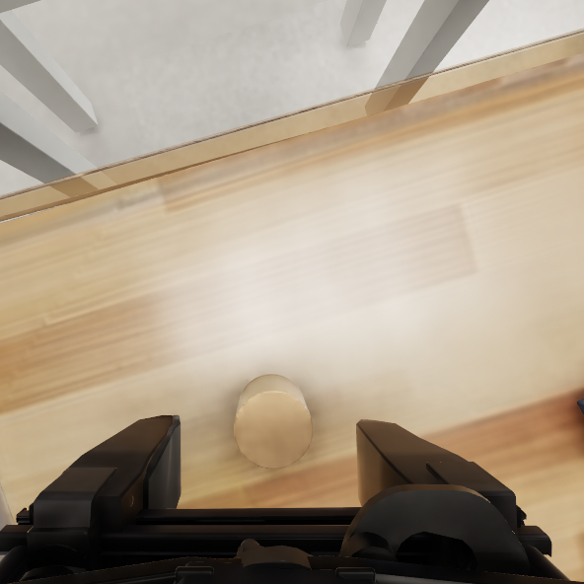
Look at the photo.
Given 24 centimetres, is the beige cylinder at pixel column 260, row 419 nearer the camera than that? Yes
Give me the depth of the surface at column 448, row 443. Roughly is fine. About 18 centimetres
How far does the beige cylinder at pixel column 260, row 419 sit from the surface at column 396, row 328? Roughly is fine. About 7 centimetres
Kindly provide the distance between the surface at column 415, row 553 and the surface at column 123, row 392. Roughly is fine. About 13 centimetres
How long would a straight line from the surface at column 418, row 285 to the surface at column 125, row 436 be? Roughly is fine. About 13 centimetres
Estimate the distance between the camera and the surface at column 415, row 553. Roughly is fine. About 7 centimetres
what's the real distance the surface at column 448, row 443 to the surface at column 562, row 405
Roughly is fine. About 5 centimetres
